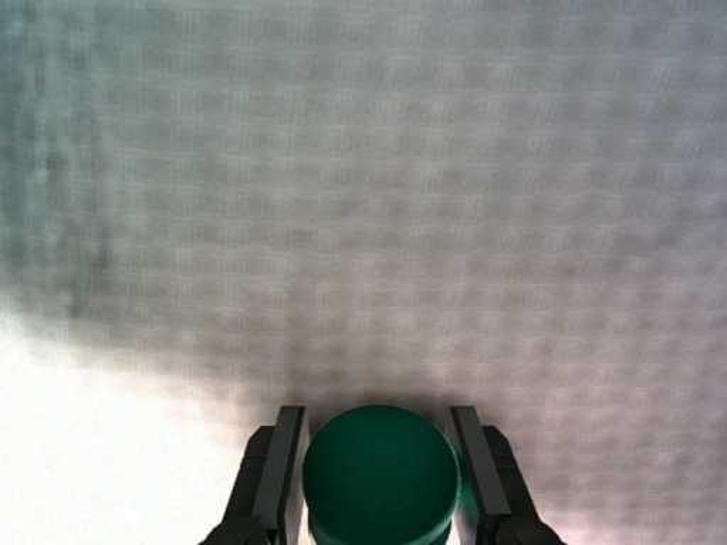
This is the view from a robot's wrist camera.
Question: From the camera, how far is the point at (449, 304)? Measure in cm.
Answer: About 12.4 cm

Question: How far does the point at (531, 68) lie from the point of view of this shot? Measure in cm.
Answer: About 10.3 cm

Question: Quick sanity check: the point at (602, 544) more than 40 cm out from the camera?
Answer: No

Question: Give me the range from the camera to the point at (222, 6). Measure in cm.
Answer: About 9.9 cm

